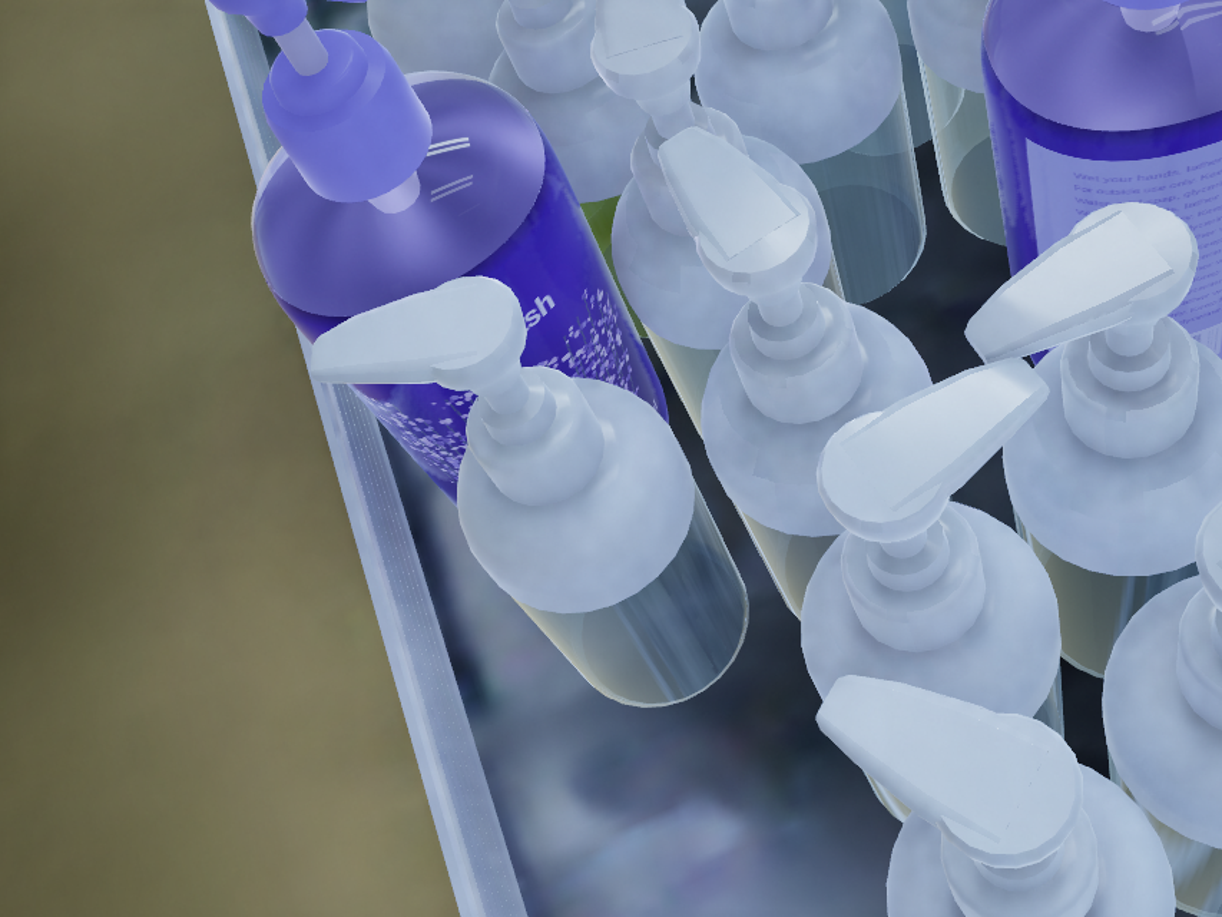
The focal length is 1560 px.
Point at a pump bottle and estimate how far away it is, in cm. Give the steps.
Pixel: (615, 570)
Endpoints: (522, 608), (700, 494)
Apparent span = sqrt((700 - 522)^2 + (608 - 494)^2) = 211 px
Physical span: about 5.0 cm
Distance from the camera = focal length * physical span / apparent span = 1560 * 5.0 / 211 = 37.0 cm
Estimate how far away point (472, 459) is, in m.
0.357
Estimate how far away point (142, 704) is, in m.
0.397
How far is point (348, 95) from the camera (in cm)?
32.4
